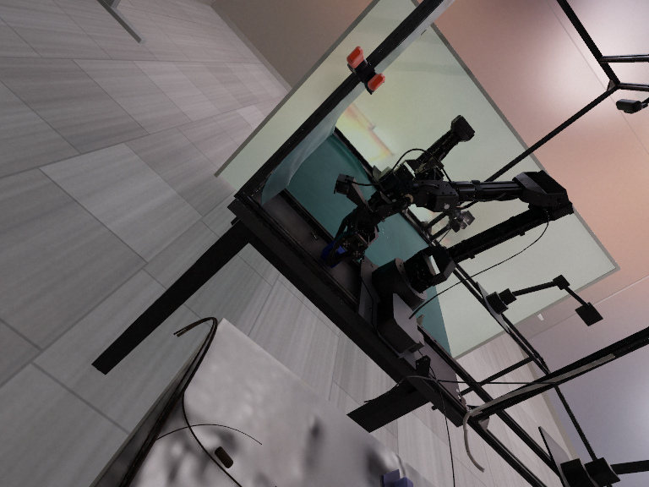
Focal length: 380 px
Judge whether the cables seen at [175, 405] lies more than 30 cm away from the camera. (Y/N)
Y
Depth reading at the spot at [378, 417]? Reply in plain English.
The depth of the spot at [378, 417] is 99.2 cm.
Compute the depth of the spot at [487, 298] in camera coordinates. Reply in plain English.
Seen from the camera, the spot at [487, 298] lies at a depth of 195.3 cm.
